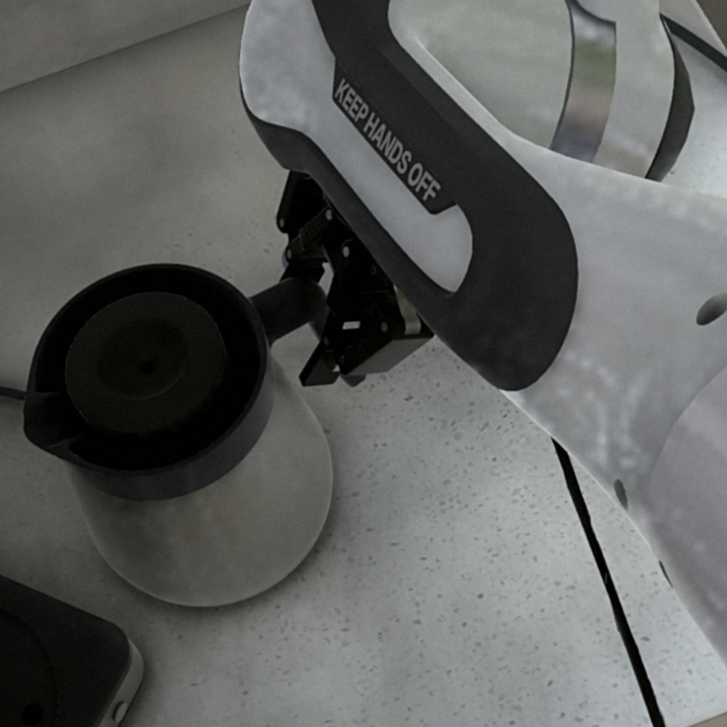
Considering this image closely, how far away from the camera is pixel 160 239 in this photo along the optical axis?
111.0cm

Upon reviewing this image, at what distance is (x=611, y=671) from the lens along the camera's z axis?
35.93 inches

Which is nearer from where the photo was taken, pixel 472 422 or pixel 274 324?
pixel 274 324

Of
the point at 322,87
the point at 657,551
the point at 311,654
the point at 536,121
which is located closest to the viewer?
the point at 657,551

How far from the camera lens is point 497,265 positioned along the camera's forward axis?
463mm

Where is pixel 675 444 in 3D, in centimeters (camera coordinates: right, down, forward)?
(8.2, 2.2, 41.7)

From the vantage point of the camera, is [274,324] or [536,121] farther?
[274,324]

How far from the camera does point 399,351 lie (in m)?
0.820

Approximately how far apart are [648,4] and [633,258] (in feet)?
0.729

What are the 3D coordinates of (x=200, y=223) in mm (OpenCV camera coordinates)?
(-115, -99, 1112)

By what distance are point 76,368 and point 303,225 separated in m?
0.151

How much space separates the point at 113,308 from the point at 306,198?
4.93 inches

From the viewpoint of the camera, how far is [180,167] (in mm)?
1139

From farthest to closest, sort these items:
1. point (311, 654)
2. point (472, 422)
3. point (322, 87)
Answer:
point (472, 422) → point (311, 654) → point (322, 87)

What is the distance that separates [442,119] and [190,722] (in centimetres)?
53.4

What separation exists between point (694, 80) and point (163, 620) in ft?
1.724

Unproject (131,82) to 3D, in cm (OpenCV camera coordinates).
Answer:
(-17.4, -21.1, 118.5)

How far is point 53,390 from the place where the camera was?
0.876 m

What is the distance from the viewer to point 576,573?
945 mm

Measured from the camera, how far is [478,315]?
470mm

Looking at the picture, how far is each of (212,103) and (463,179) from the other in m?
0.710

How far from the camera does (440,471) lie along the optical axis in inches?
39.00

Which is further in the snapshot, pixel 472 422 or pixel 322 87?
pixel 472 422
